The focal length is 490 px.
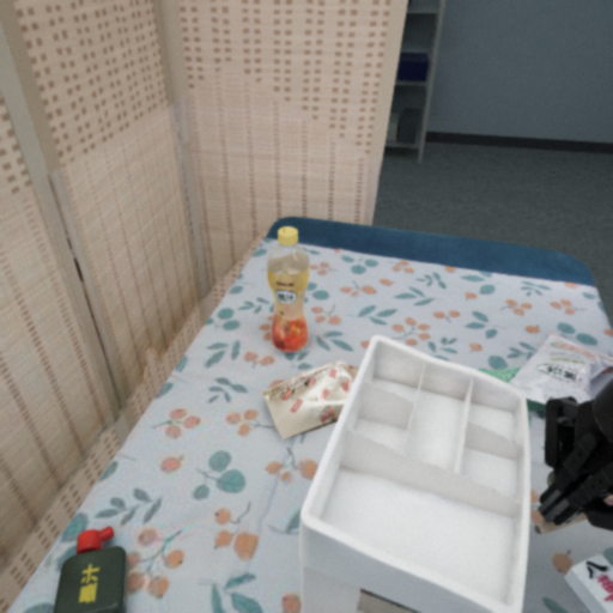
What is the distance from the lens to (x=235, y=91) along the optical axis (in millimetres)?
1135

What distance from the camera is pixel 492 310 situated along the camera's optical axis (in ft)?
3.111

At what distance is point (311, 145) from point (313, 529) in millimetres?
1005

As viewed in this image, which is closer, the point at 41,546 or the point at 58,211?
the point at 58,211

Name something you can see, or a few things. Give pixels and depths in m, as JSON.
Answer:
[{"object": "white compartmented container", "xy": [479, 439], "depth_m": 0.442}, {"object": "drink bottle", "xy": [286, 260], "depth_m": 0.740}]

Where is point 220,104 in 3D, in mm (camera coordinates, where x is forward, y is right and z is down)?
(1156, -201, -473)

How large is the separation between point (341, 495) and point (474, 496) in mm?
107

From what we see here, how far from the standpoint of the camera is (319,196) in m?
1.257

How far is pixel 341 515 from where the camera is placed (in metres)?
0.399

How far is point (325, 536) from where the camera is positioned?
0.336 metres

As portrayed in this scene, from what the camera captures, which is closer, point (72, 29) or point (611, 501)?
point (611, 501)

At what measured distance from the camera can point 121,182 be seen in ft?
3.166

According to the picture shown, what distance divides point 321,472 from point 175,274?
3.267 feet

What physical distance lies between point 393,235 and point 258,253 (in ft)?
1.090

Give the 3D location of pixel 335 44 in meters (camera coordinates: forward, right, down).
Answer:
(1.055, 0.063, -0.560)

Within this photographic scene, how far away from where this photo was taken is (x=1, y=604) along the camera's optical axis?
2.781 feet

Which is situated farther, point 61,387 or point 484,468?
point 61,387

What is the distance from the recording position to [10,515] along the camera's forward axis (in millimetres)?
823
